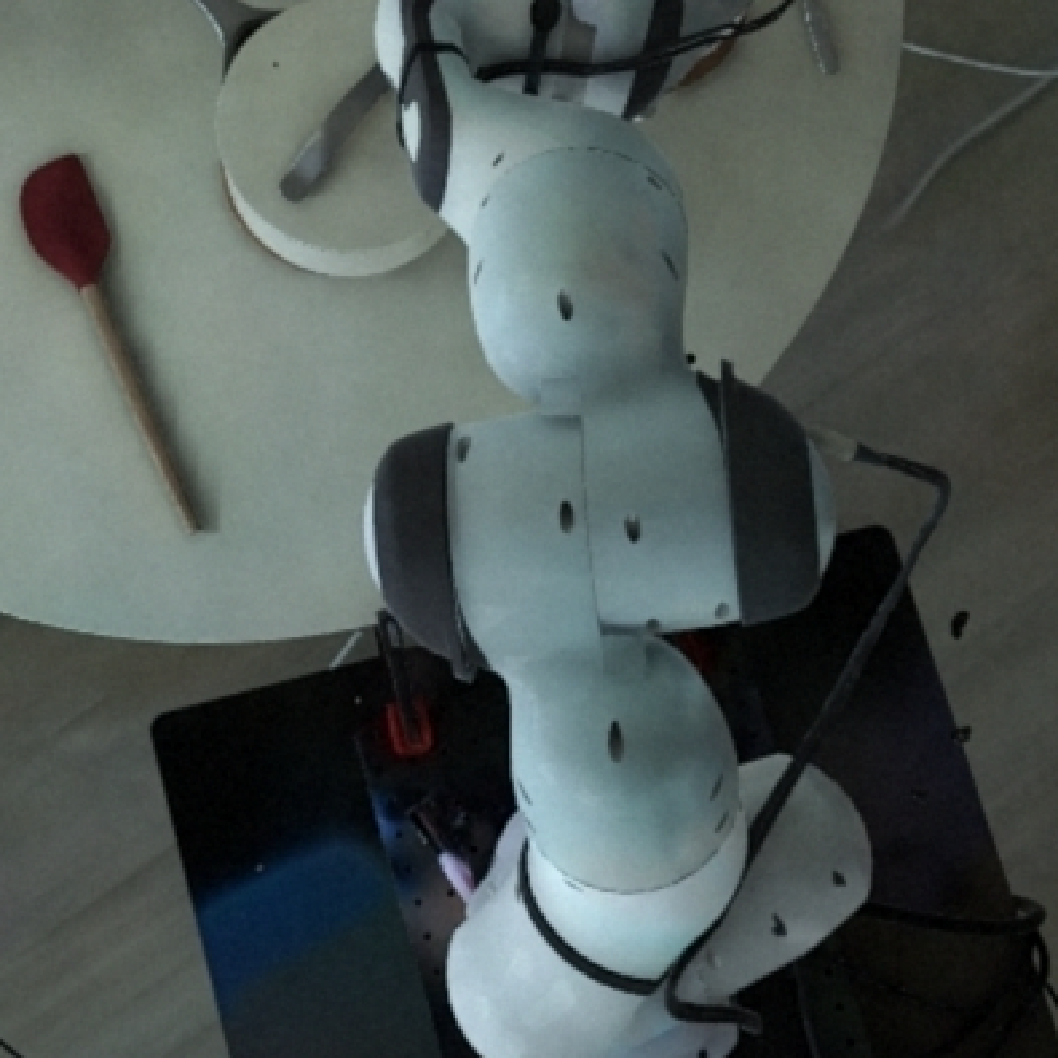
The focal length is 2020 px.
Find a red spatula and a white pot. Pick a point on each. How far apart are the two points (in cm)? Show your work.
Red spatula: at (68, 204), depth ≈ 161.9 cm
White pot: at (229, 17), depth ≈ 154.5 cm
Gap across the image ≈ 19.3 cm
Depth gap = 161.9 - 154.5 = 7.4 cm
Total distance = sqrt(gap across the image^2 + depth gap^2) = sqrt(19.3^2 + 7.4^2) = 20.7 cm
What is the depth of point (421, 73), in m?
1.121
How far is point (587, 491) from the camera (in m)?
0.909
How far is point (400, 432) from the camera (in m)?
1.586
